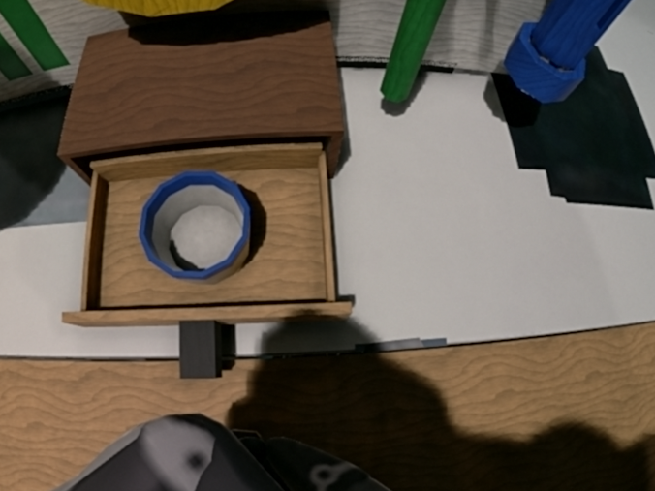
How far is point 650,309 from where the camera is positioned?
0.720 ft

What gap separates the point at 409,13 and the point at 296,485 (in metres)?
0.176

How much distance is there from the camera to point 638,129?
0.262 meters

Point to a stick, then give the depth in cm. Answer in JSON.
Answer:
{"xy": [400, 81], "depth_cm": 19.3}

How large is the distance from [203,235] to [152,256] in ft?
0.117

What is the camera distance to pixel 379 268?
211 mm

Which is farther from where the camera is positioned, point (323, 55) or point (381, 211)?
point (381, 211)

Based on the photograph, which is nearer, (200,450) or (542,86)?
(200,450)

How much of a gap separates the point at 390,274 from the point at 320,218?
1.80 inches

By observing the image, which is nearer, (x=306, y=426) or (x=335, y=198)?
(x=306, y=426)

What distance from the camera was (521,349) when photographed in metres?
0.204

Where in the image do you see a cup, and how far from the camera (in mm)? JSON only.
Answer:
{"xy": [198, 235], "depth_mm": 195}

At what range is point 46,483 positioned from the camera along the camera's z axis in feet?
0.529

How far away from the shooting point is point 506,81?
0.256 m

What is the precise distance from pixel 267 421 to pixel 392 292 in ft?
0.291

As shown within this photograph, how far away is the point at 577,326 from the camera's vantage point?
211mm

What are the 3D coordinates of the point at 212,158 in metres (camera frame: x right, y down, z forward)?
(-0.055, -0.043, 0.194)

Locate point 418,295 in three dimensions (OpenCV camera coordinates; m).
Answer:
(0.046, 0.025, 0.208)

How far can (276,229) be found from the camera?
20.2 centimetres
